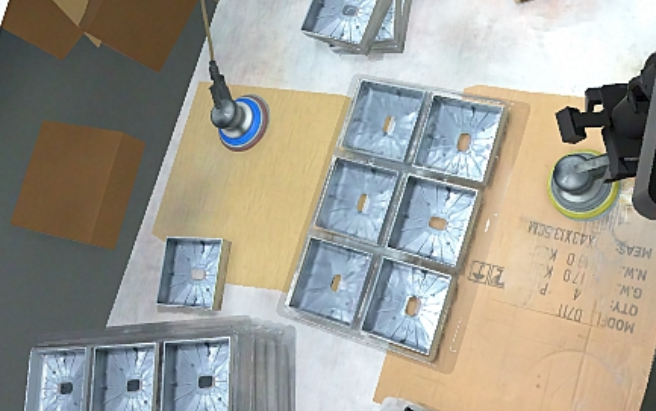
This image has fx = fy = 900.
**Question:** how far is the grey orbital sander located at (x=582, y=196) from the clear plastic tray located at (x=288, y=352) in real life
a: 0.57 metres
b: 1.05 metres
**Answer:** a

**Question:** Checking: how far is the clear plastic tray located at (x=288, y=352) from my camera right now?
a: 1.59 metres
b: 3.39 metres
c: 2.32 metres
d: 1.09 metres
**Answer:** a

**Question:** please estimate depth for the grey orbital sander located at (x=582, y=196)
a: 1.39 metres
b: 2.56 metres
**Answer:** a

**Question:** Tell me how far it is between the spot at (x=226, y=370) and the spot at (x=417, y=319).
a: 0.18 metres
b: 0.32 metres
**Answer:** b

